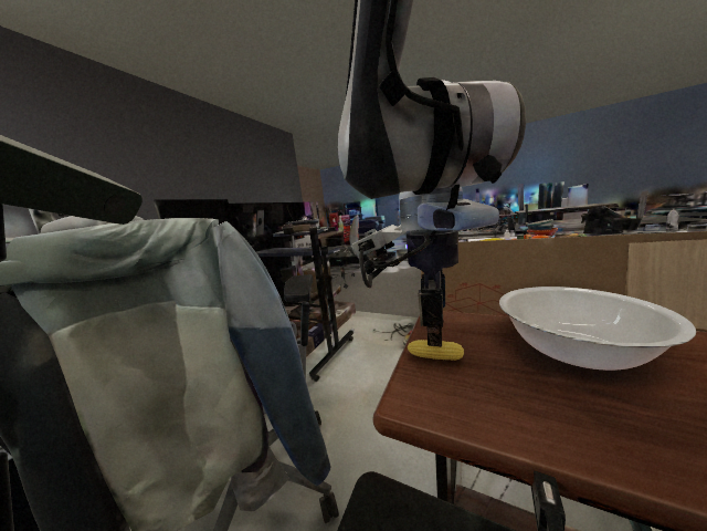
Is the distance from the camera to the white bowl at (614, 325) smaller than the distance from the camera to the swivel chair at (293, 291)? Yep.
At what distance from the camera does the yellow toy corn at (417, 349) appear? 0.398 m.
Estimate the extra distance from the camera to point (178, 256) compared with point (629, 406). 0.218 m.
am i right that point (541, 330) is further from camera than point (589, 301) Nope.
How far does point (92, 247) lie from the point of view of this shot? 0.447 m.
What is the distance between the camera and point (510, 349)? 0.402 m.
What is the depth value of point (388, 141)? 0.199 m.
